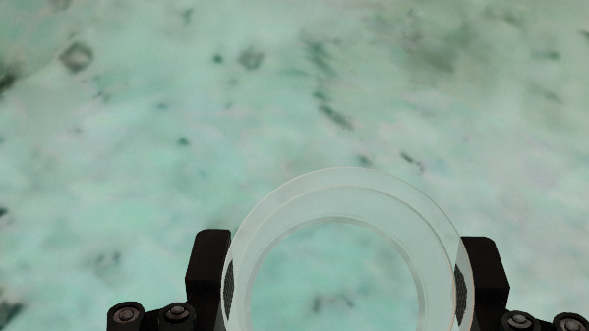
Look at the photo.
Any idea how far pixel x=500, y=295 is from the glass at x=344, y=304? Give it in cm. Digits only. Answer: 3.5
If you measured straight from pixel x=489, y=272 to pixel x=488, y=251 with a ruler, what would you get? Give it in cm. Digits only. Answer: 0.7
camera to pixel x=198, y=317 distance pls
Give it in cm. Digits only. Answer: 14.2
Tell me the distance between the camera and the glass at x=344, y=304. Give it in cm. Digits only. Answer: 13.8
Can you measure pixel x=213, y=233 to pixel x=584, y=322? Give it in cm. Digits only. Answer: 8.2
